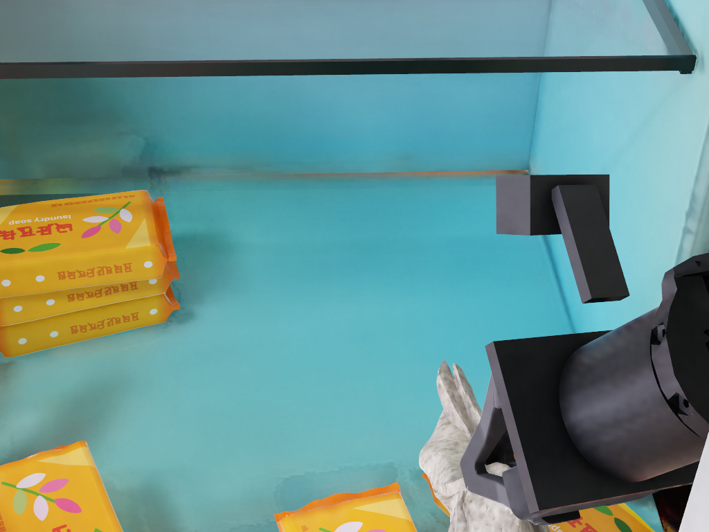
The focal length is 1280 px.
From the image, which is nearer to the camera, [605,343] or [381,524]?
[605,343]

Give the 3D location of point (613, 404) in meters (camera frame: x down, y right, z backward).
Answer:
(0.050, 0.093, -0.461)

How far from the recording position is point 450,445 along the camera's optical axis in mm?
627

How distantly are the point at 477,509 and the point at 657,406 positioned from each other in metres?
0.148

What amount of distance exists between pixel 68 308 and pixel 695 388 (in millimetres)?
496

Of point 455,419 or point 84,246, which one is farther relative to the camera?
point 84,246

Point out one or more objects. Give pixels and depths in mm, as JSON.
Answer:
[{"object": "yellow soap package", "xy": [61, 239], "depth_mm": 799}]

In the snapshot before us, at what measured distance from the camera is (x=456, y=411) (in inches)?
25.40

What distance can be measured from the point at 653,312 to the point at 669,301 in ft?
0.053

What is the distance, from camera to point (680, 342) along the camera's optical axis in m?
0.438

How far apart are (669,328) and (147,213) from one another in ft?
1.500

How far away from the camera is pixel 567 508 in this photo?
50.0 centimetres

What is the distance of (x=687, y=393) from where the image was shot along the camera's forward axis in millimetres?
431

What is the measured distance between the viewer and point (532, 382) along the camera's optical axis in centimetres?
48.5

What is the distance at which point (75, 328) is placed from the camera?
2.762 ft

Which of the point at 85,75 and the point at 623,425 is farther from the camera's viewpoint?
the point at 85,75

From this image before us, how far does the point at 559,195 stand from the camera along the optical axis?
0.509m

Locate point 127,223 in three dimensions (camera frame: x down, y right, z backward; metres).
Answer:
(-0.027, -0.145, -0.813)
